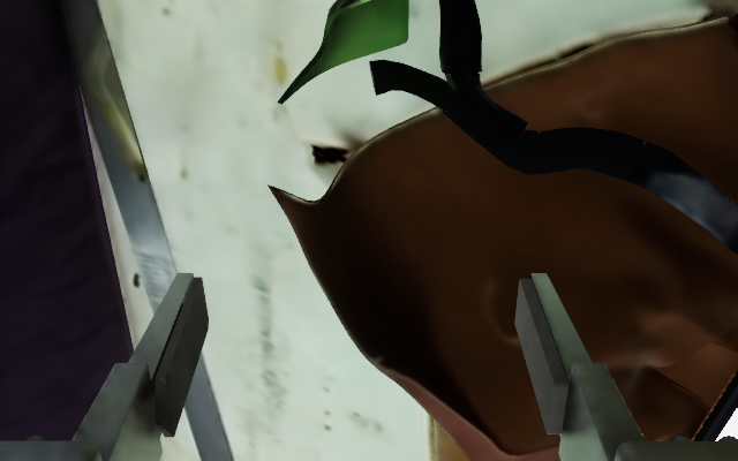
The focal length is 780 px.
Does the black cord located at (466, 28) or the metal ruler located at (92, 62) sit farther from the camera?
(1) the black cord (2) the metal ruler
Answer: (2) the metal ruler
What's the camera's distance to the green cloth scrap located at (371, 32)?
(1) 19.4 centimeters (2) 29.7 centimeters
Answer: (2) 29.7 centimeters
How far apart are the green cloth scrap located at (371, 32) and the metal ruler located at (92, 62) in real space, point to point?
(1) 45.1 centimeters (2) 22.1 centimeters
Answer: (2) 22.1 centimeters
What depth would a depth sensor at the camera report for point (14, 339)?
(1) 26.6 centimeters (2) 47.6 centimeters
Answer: (2) 47.6 centimeters
